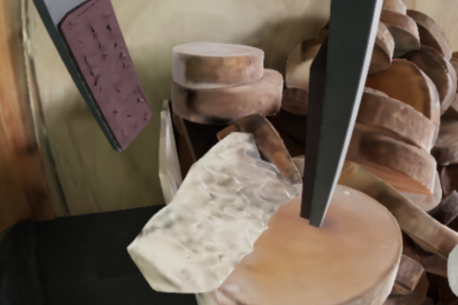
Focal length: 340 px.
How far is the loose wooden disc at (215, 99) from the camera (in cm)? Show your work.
True span ≈ 7.1 cm
Edge pixels: (172, 104), (281, 92)
Span in pixels = sqrt((281 - 172)^2 + (104 - 92)^2) = 110 px
Distance from the camera = focal length * true span / span in pixels = 340 * 7.1 / 110 = 21.9 cm
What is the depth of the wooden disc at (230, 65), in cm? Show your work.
True span ≈ 5.8 cm
Edge pixels: (172, 65), (263, 65)
Span in pixels = 263 - 172 = 91 px
Distance from the camera = focal length * true span / span in pixels = 340 * 5.8 / 91 = 21.7 cm
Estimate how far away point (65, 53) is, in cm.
8.6
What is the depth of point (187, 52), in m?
0.207
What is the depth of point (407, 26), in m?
0.241
